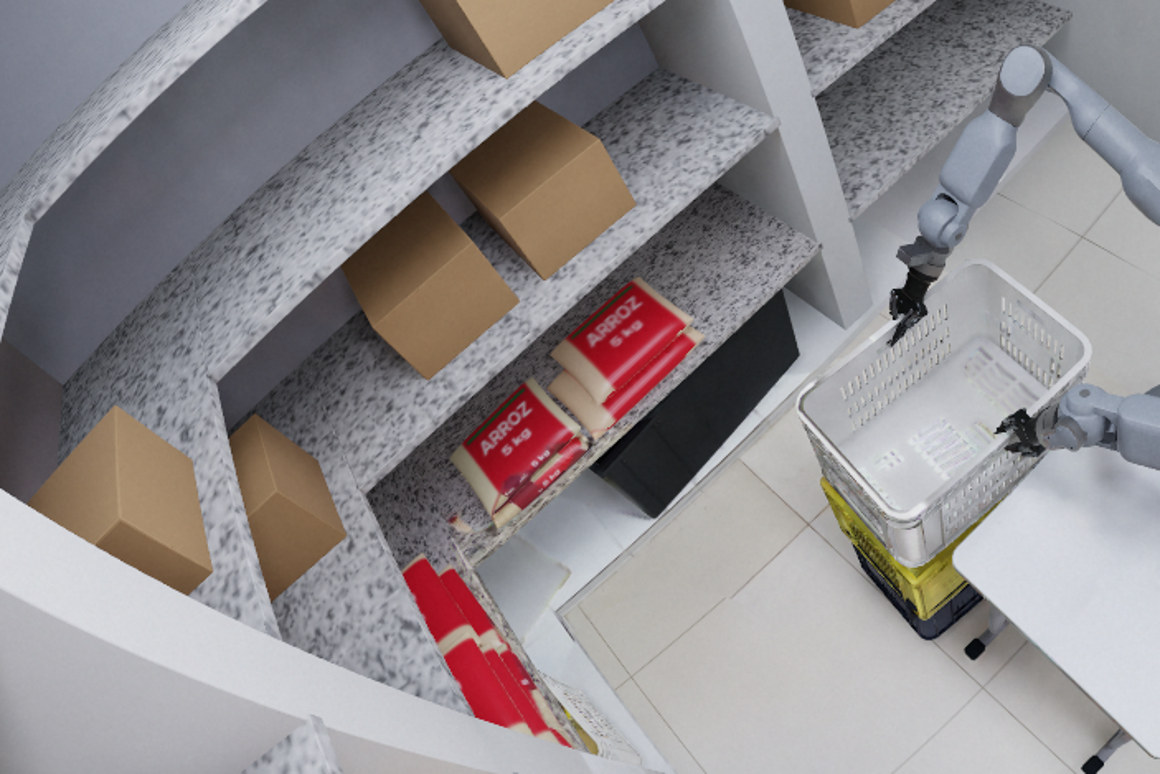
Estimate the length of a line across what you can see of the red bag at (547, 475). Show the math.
True span ≈ 36.6 cm
Opposite edges: (496, 525), (586, 439)
Span in the image = √((586 - 496)² + (525 - 439)²) = 124 px
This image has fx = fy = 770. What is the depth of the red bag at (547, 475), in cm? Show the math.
Distance = focal length × true span / span in the image = 770 × 36.6 / 124 = 227.3 cm
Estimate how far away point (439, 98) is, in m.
1.725
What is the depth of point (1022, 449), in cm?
128.3
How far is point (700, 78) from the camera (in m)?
2.219
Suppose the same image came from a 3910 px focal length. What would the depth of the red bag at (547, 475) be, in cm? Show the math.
Distance = focal length × true span / span in the image = 3910 × 36.6 / 124 = 1154.1 cm
